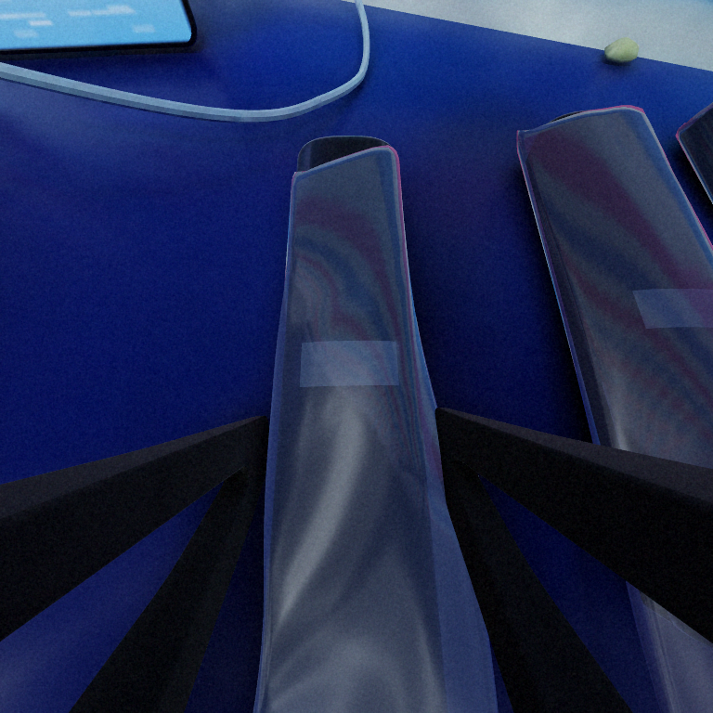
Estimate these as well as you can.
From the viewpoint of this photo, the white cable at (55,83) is 6.9 cm away.
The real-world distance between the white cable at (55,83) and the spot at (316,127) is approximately 9.3 cm.
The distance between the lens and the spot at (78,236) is 10.0 cm.
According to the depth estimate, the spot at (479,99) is 12.4 cm from the camera.
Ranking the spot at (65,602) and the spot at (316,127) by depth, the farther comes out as the spot at (316,127).
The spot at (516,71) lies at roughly 13.1 cm from the camera.
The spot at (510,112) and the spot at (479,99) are 1.8 cm apart.
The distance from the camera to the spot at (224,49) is 13.8 cm.
